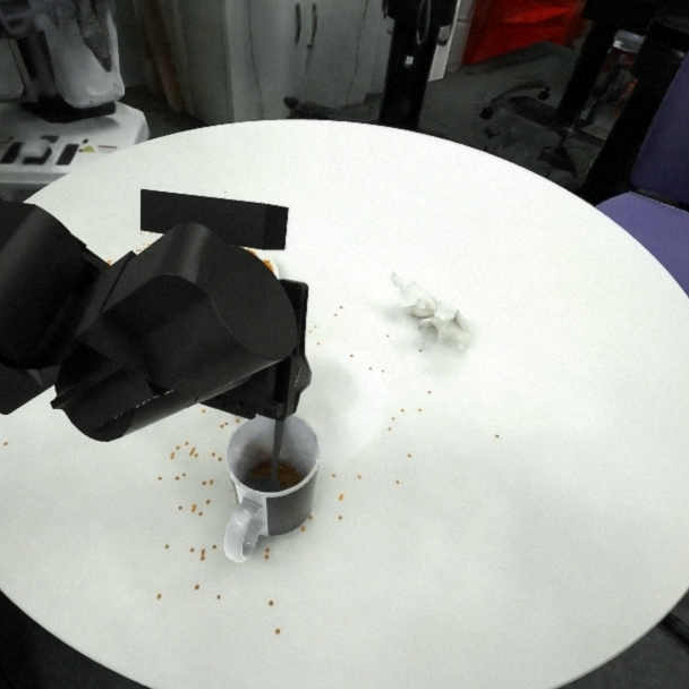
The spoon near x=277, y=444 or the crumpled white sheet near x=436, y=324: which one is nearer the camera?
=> the spoon
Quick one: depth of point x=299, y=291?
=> 31.2 cm
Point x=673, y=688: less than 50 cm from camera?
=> no
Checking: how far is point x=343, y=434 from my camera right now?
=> 55.5 cm
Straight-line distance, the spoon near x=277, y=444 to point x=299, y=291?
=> 19.9 cm
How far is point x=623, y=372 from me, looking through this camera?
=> 66.8 cm
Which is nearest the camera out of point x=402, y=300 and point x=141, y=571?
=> point x=141, y=571
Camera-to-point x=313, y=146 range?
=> 106.6 cm
